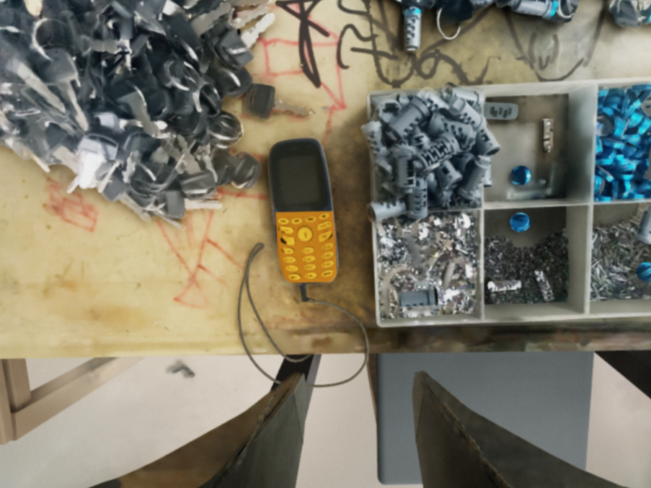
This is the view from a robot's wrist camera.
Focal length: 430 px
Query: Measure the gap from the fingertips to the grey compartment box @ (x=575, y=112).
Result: About 30.7 cm.
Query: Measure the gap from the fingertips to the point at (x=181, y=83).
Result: About 27.4 cm.
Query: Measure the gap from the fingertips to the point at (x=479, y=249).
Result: About 23.3 cm.
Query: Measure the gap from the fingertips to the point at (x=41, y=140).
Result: About 32.3 cm.
